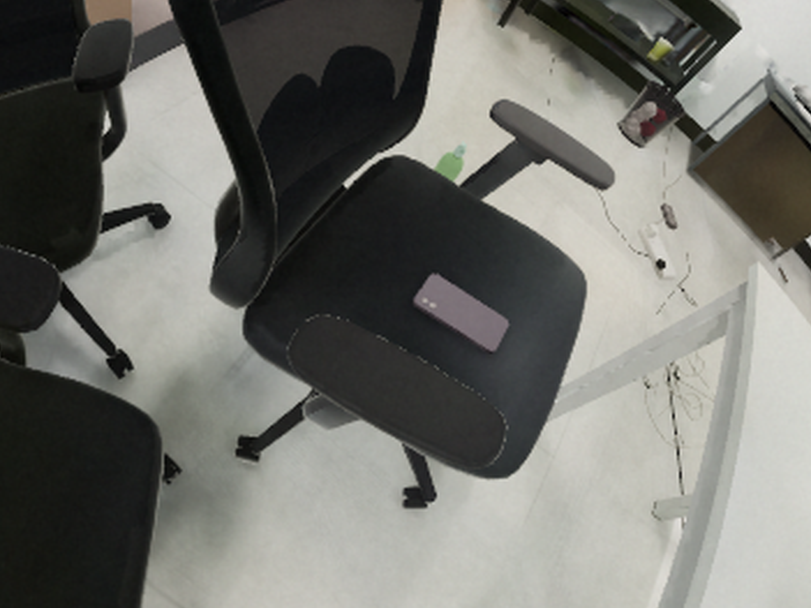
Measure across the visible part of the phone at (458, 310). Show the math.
True span ≈ 14.7 cm
Opposite edges: (420, 286), (501, 338)
Span in pixels = √((501 − 420)² + (338 − 286)²) = 96 px
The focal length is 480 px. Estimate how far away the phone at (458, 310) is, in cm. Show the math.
Depth = focal length × true span ÷ span in pixels = 480 × 14.7 ÷ 96 = 73.5 cm
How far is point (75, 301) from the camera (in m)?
0.767
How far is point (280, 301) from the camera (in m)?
0.642
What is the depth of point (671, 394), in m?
1.554
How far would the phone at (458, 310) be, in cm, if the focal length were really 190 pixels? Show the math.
Depth = focal length × true span ÷ span in pixels = 190 × 14.7 ÷ 96 = 29.1 cm
